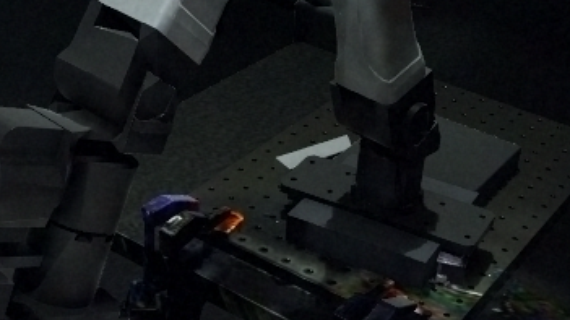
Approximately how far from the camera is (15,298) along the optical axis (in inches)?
27.00

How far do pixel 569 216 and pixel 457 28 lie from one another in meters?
0.48

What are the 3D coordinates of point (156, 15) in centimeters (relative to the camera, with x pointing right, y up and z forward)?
(-8.0, 9.0, 65.0)

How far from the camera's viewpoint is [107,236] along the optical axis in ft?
2.31

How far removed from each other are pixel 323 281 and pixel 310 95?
1.287 ft

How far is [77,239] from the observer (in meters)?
0.68

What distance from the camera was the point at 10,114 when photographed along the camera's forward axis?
63.3 centimetres

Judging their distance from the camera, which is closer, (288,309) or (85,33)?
(85,33)

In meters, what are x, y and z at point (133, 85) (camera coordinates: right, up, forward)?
(-0.095, 0.047, 0.652)

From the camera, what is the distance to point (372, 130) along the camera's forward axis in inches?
35.87

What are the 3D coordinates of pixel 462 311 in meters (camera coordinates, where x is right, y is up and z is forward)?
(0.157, -0.134, 0.921)

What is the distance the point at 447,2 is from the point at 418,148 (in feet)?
2.37

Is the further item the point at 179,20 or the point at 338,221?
the point at 338,221

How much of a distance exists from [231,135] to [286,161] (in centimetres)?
13.2

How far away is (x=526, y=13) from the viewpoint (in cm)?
157.5

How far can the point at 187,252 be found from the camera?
0.98 metres

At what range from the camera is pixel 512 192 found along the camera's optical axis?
110.2 cm

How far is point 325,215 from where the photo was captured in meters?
0.98

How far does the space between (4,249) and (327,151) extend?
48.2 cm

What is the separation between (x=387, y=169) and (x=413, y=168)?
2.5 cm
